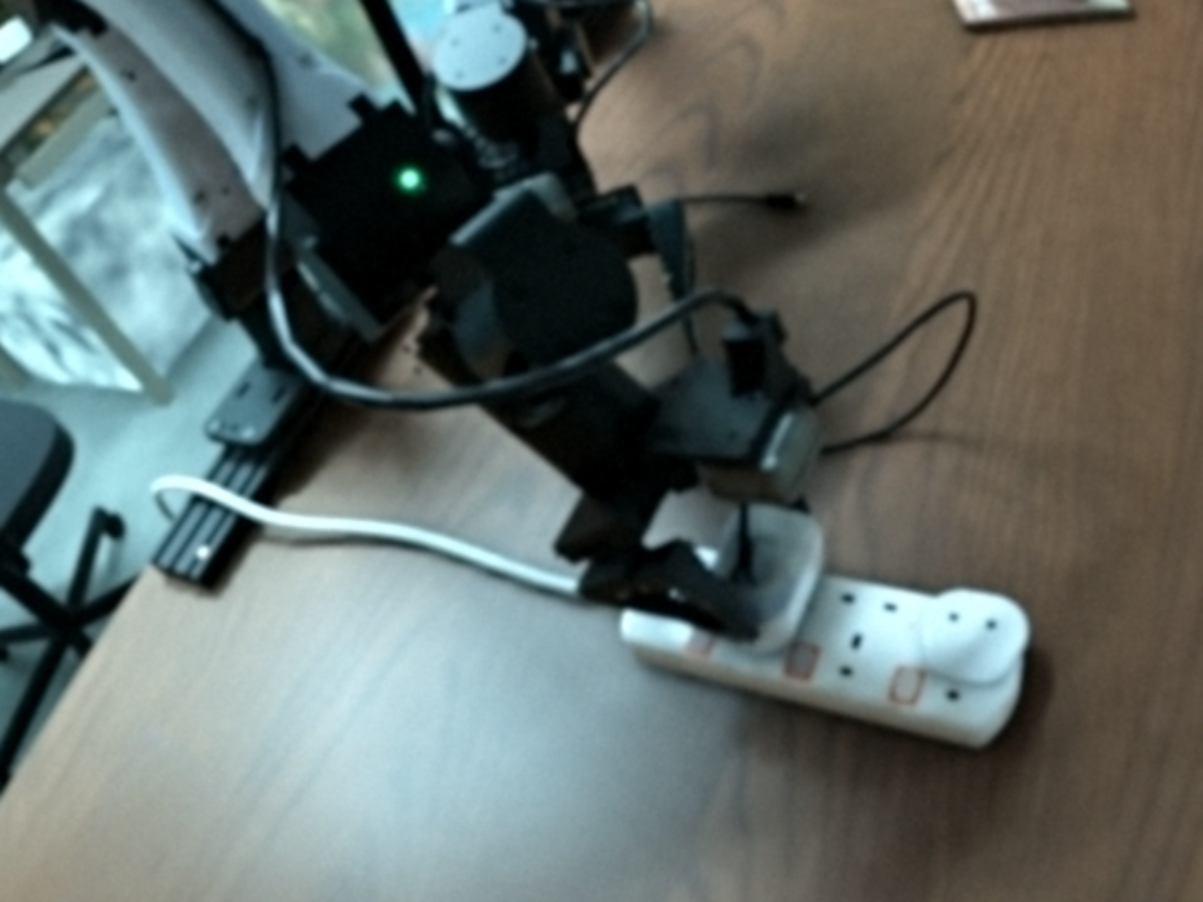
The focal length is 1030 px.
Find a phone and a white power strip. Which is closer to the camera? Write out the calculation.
Phone: pixel (1081, 0), depth ≈ 72.1 cm
White power strip: pixel (842, 660), depth ≈ 47.7 cm
Depths: 47.7 < 72.1
Closer: white power strip
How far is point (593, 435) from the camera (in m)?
0.444
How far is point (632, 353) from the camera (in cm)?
69.1
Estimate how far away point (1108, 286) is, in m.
0.561
